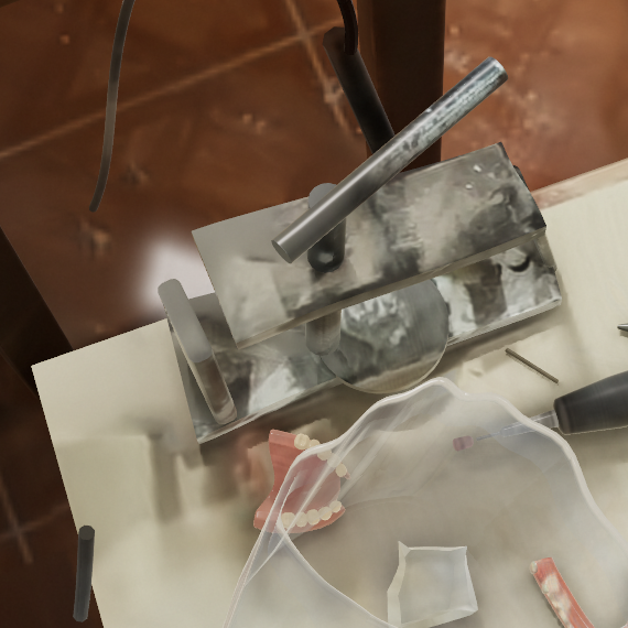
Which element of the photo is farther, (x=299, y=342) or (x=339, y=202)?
(x=299, y=342)

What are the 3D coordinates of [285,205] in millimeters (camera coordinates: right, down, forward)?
(-13, -52, 1061)

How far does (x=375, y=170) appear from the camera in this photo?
1005mm

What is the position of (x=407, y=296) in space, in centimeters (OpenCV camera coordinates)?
(4.9, -0.9, 116.0)

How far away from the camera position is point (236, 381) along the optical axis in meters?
1.156

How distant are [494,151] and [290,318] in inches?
5.11

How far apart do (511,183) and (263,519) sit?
217 millimetres

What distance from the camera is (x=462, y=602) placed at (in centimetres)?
111.1

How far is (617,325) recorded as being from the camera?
1.168 metres

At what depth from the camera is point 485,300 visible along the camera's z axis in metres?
1.166

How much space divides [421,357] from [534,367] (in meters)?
0.062

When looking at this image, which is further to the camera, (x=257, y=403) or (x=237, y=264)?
(x=257, y=403)

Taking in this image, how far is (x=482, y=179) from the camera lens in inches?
42.04

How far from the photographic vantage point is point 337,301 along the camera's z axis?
3.435 ft

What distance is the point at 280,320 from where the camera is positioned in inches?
41.13

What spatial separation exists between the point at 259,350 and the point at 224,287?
115mm

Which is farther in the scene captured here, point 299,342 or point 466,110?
point 299,342
